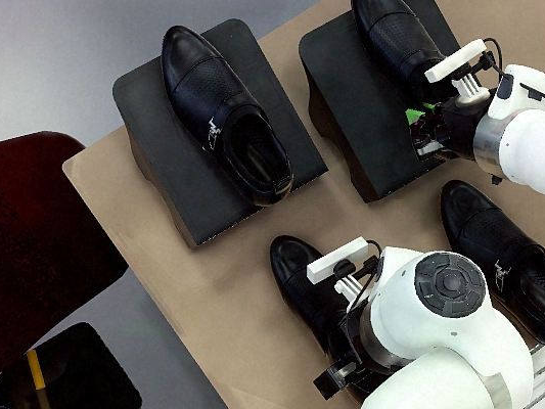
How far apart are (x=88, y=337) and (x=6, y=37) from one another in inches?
43.74

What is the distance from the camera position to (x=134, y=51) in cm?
264.4

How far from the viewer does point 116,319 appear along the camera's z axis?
2.452m

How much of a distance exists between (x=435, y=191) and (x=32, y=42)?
1.316m

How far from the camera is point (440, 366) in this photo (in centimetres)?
107.7

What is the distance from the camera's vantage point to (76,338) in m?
1.754

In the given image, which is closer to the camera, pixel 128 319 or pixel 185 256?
pixel 185 256

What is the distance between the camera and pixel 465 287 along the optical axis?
106.5 centimetres

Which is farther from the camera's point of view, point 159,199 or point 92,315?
point 92,315

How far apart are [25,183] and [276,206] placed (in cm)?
39.7

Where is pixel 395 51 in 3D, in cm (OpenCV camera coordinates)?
(16.1, -20.1, 149.4)

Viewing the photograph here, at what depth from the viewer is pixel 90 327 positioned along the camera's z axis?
176.3cm

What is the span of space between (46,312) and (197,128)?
38.8 cm

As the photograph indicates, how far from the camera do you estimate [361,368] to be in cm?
127.2

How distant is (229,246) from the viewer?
62.90 inches

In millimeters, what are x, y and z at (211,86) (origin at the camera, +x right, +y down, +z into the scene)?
(-81, -156, 1492)

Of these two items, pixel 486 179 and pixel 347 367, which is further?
pixel 486 179
